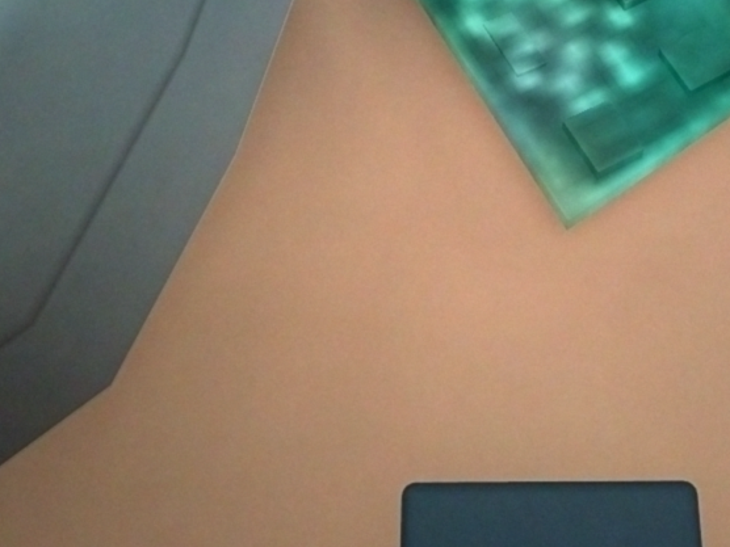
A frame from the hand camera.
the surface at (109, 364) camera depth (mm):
121
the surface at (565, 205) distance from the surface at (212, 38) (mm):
39
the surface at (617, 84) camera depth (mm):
132
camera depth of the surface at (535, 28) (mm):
135
